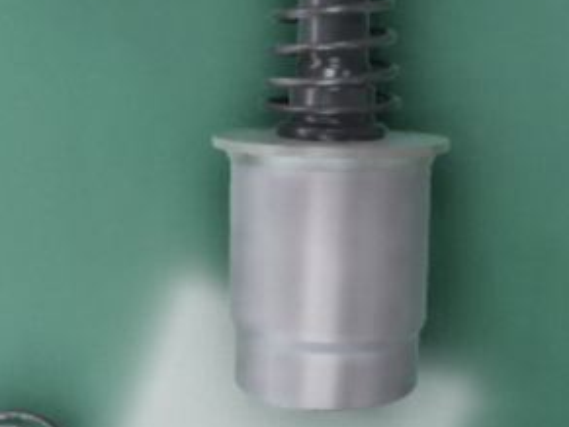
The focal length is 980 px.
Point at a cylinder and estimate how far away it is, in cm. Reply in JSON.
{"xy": [352, 337], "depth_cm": 11.8}
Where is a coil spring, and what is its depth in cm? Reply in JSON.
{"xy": [284, 108], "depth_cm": 12.2}
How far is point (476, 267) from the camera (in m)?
0.142
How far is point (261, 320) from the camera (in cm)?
12.0
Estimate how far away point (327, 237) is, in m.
0.116
